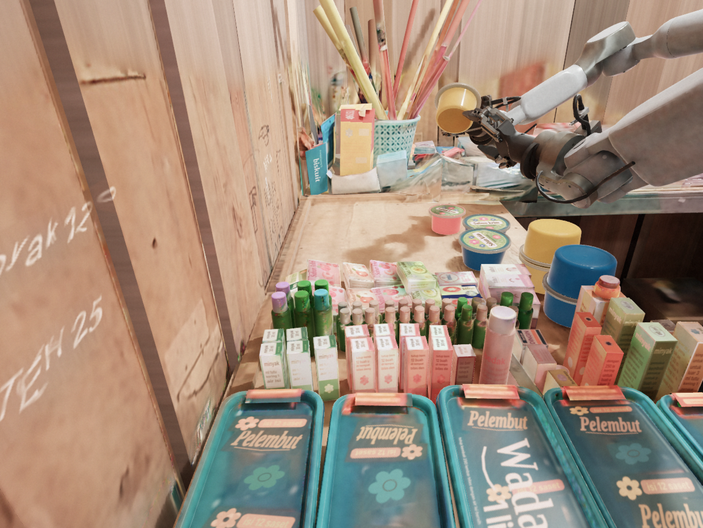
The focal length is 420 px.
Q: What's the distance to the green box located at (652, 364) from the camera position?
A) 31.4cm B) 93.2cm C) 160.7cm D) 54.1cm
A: D)
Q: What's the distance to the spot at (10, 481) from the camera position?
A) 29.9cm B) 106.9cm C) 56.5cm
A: A)
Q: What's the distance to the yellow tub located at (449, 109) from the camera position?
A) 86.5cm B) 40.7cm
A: A)
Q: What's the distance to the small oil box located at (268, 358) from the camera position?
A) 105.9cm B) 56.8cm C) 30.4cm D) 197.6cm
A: B)
